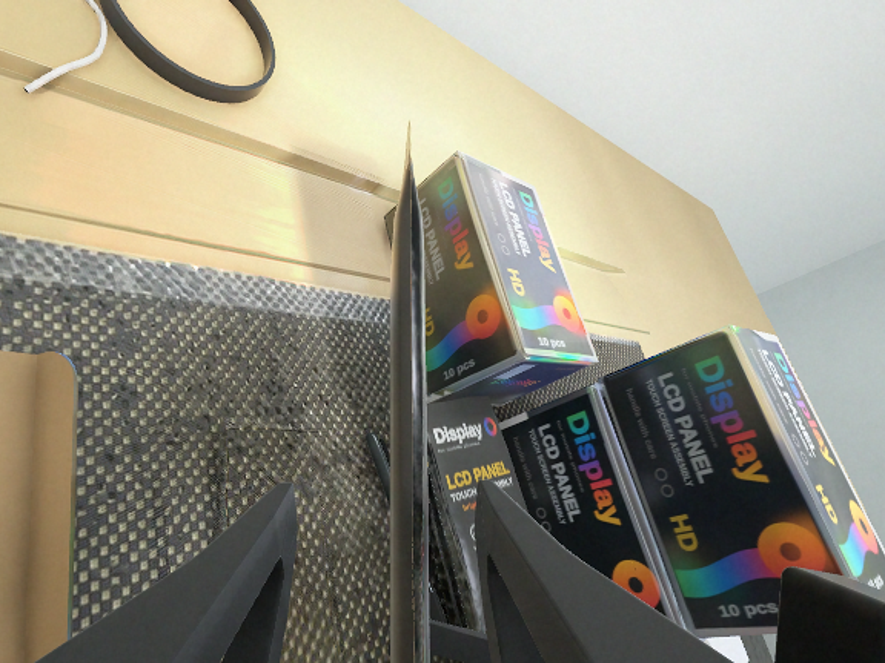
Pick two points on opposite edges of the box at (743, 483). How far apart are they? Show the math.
Actual span ≈ 13.2 cm
Edge pixels: (648, 518), (834, 452)
Span in pixels = √((834 - 648)² + (518 - 452)²) = 197 px
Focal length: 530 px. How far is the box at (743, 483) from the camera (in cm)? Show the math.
Distance from the camera = focal length · actual span / span in pixels = 530 · 13.2 / 197 = 35.5 cm
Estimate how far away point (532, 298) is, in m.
0.398
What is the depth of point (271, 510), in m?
0.093
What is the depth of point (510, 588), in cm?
8.3
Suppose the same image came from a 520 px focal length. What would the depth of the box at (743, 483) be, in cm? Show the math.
Distance from the camera = focal length · actual span / span in pixels = 520 · 13.2 / 197 = 34.8 cm
